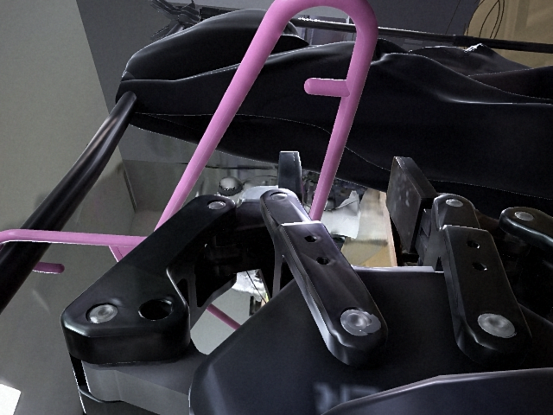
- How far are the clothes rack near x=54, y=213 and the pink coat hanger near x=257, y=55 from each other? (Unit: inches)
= 8.8
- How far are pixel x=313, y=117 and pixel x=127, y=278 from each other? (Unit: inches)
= 17.7
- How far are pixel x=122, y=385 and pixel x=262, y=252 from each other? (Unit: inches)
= 2.2
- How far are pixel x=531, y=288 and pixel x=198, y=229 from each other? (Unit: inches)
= 4.0
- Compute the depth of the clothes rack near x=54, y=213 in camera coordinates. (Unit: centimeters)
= 30.5
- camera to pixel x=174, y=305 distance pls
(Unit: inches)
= 3.5
